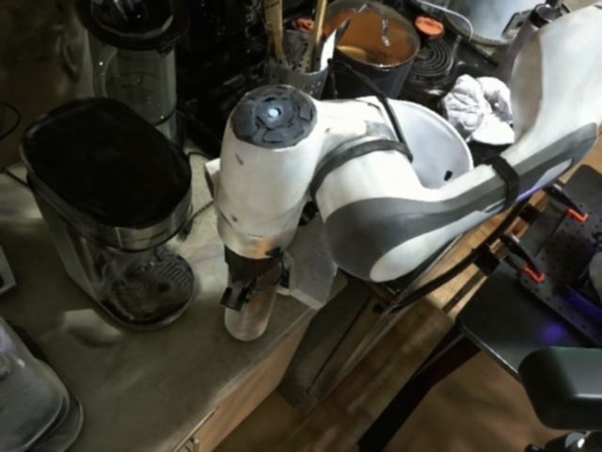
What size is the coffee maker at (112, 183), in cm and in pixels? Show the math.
Physical size: about 37.0 cm
Edges: (75, 99), (174, 319)
Apparent size = sqrt((174 - 75)^2 + (319 - 99)^2) = 241 px
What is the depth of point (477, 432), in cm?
173.8
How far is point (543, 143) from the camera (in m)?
0.449
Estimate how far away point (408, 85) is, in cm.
124.8
